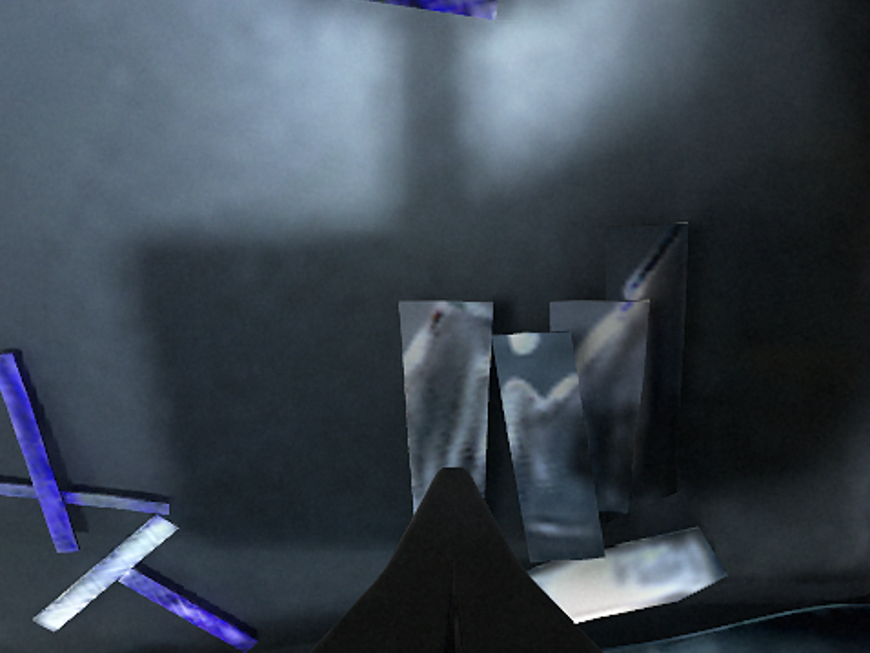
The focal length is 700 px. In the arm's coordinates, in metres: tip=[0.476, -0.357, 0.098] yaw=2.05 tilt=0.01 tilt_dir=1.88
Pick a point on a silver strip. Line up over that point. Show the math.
Silver strip: pixel (437, 422)
Spot straight below the gripper: (450, 423)
Offset right in the image ≈ -0.003 m
Offset up in the image ≈ 0.001 m
Image right, in the arm's axes = (cos(yaw), sin(yaw)) = (cos(2.05), sin(2.05)) = (-0.461, 0.887)
Image up, in the arm's axes = (-sin(yaw), cos(yaw)) = (-0.887, -0.461)
Move = offset right · image right + offset up · image up = -0.003 · (-0.461, 0.887) + 0.001 · (-0.887, -0.461) = (0.000, -0.003) m
New position = tip + move = (0.476, -0.357) + (0.000, -0.003) = (0.476, -0.360) m
Distance to move = √(0.000² + (-0.003)²) = 0.003 m
Already lined up (within 0.02 m)? 0.003 < 0.02, so yes
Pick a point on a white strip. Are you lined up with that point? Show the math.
White strip: pixel (99, 582)
Spot straight below the gripper: (450, 423)
Offset right in the image ≈ -0.072 m
Offset up in the image ≈ -0.037 m
Image right, in the arm's axes = (cos(yaw), sin(yaw)) = (cos(2.05), sin(2.05)) = (-0.461, 0.887)
Image up, in the arm's axes = (-sin(yaw), cos(yaw)) = (-0.887, -0.461)
Move = offset right · image right + offset up · image up = -0.072 · (-0.461, 0.887) + (-0.037) · (-0.887, -0.461) = (0.066, -0.047) m
New position = tip + move = (0.476, -0.357) + (0.066, -0.047) = (0.542, -0.404) m
Distance to move = √(0.066² + (-0.047)²) = 0.081 m
Lined up (within 0.02 m)? 0.081 ≥ 0.02, so no
